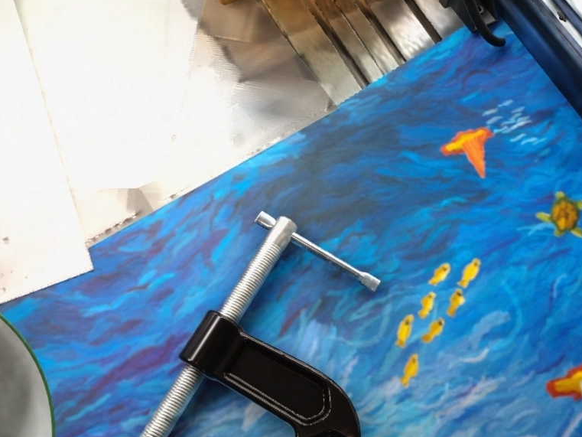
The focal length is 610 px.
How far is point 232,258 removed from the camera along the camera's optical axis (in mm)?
460

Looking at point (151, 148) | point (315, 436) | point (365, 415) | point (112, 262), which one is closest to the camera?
point (315, 436)

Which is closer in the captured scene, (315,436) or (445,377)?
(315,436)

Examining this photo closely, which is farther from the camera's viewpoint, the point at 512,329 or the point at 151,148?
the point at 151,148

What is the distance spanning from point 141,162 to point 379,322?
22.2 cm

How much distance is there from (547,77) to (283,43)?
22.8cm

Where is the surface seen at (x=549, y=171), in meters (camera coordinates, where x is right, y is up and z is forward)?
(0.207, 0.037, 0.489)

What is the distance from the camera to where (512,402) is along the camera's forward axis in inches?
16.80

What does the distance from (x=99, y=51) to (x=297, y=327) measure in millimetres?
287

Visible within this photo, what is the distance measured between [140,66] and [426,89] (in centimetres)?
24.2

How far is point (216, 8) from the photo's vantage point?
54.0cm

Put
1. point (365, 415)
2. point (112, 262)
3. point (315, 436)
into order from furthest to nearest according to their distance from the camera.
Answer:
point (112, 262)
point (365, 415)
point (315, 436)

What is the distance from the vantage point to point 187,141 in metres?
0.493

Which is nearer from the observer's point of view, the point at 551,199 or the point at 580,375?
the point at 580,375

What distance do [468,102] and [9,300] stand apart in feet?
1.285

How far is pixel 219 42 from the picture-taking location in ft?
1.730

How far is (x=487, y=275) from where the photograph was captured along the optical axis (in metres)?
0.459

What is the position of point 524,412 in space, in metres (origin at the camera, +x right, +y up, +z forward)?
(0.162, -0.134, 0.425)

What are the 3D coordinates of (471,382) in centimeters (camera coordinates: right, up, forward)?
(12.7, -11.5, 43.1)

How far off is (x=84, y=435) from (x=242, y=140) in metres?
0.246

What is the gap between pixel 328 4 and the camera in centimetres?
54.6

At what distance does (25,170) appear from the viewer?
0.477 metres

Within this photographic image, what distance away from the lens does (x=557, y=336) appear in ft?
1.455
